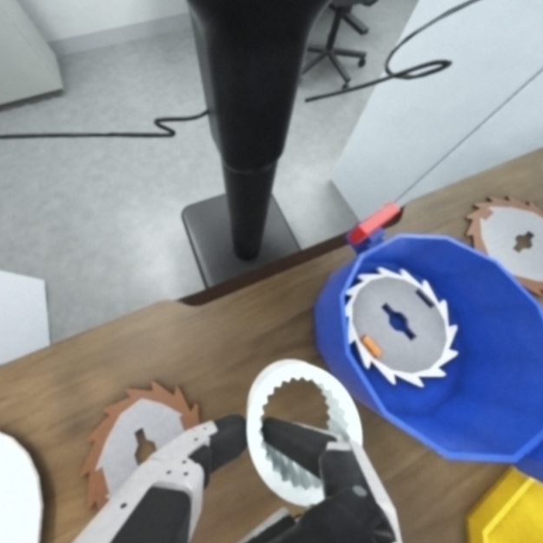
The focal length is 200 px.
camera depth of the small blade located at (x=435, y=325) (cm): 25.6
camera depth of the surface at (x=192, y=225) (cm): 86.0
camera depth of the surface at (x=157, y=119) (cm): 26.5
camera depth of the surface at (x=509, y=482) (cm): 23.9
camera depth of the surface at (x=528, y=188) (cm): 36.8
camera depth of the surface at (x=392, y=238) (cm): 21.6
